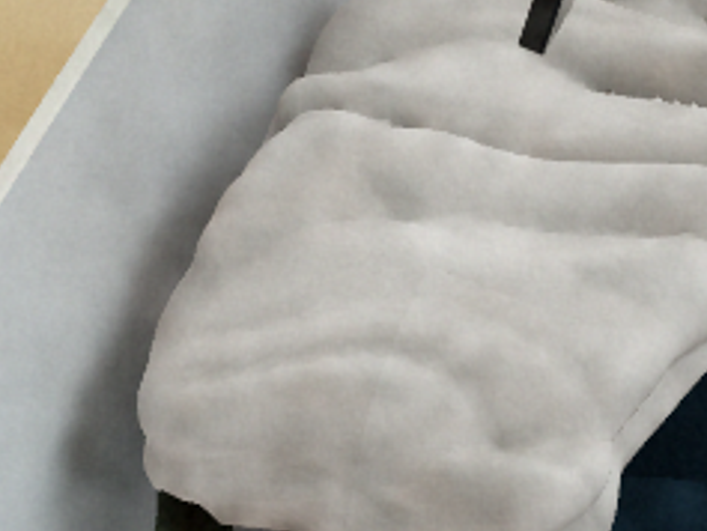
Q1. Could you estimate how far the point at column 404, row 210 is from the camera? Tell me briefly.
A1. Roughly 1.010 m.

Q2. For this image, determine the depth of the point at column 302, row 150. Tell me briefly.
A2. 1.014 m or so.

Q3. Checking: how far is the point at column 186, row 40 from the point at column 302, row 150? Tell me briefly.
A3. About 0.039 m, straight-line.

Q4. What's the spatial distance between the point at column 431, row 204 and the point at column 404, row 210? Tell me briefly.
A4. Looks like 0.007 m.

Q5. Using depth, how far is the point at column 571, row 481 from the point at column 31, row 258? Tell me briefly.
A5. Somewhere around 0.130 m.

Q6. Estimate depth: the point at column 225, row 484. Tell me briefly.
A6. 0.964 m from the camera.

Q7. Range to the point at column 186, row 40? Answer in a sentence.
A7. The point at column 186, row 40 sits about 1.019 m away.

